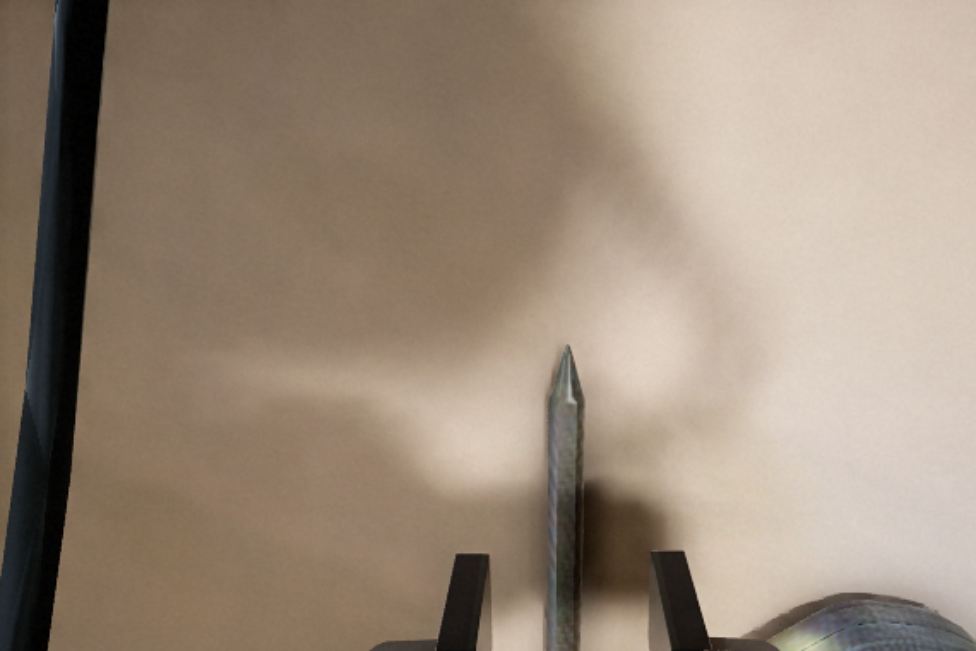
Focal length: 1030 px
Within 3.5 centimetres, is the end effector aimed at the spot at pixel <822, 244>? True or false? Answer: False
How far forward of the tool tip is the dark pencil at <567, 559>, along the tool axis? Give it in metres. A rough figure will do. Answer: 0.04 metres
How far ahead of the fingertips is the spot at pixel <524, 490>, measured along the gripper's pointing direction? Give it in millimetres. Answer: 43 millimetres
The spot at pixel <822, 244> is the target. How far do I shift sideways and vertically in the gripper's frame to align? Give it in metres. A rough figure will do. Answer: Right by 0.06 metres; up by 0.06 metres
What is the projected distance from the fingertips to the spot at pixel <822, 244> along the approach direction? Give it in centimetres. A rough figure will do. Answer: 4 centimetres
